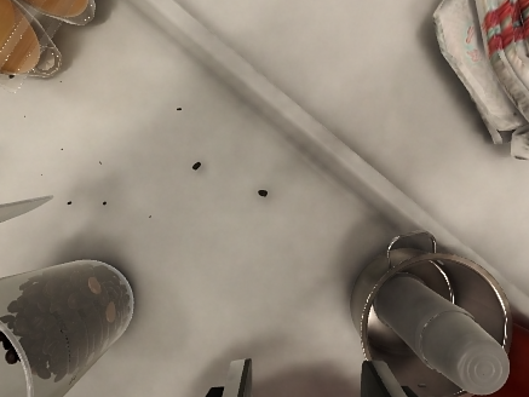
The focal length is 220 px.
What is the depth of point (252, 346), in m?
0.177
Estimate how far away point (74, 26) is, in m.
0.170
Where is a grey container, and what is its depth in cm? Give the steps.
Position in the image: (415, 315)
Edge pixels: (420, 359), (466, 311)
Size in the image = sqrt((466 - 420)^2 + (359 - 311)^2) = 66 px
Real size: about 3.8 cm
Distance from the camera = focal length * real size / size in the image = 220 * 3.8 / 66 = 12.7 cm
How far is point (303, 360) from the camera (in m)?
0.177
